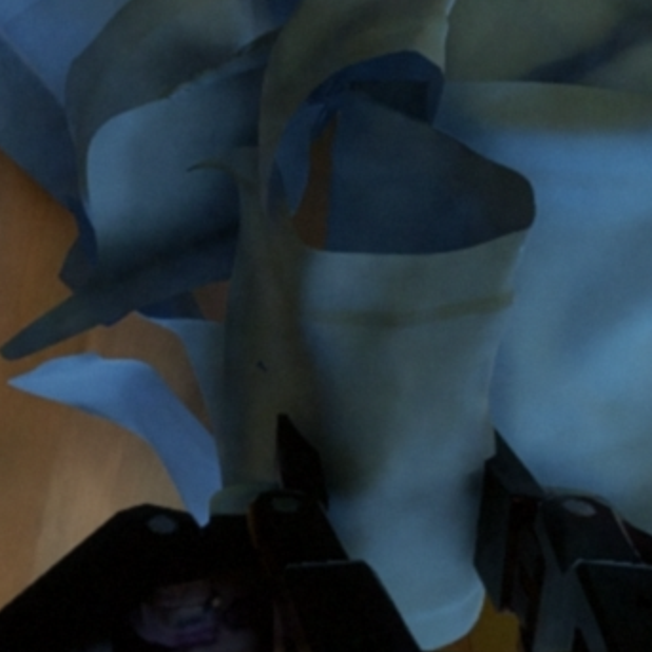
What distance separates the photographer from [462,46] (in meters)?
0.200

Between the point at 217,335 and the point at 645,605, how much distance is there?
15.3 centimetres

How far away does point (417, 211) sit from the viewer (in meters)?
0.160

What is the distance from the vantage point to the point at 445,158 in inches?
5.81

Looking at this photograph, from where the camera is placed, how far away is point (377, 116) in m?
0.157

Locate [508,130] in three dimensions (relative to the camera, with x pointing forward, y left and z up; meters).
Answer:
(0.157, -0.033, 0.035)

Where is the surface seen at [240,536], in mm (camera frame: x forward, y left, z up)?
(125, 13, -32)

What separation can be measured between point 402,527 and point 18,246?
25.2 cm

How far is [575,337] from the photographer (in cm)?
18.0

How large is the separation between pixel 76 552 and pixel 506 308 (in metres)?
0.073

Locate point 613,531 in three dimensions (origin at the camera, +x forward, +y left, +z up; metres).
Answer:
(0.123, -0.041, -0.030)

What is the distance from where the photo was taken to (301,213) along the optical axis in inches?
13.36

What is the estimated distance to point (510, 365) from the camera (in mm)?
186

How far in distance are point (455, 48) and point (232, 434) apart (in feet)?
0.348

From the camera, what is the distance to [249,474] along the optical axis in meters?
0.206

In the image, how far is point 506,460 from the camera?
152 millimetres
